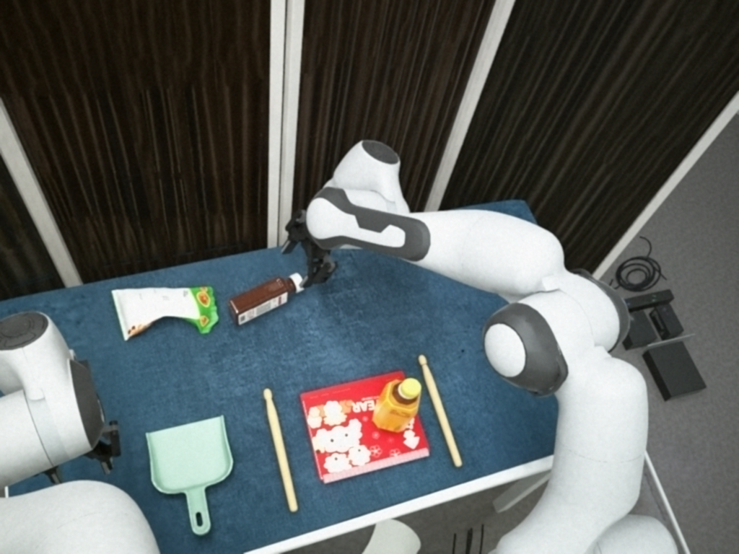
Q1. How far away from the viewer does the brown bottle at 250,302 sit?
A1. 1.45 m

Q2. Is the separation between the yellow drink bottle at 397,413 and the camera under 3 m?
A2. Yes

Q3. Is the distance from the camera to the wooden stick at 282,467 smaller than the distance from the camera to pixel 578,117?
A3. Yes

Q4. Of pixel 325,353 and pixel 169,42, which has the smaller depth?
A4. Pixel 169,42

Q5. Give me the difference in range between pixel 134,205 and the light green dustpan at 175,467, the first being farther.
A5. 0.26 m

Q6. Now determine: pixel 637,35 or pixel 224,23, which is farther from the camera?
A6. Pixel 637,35

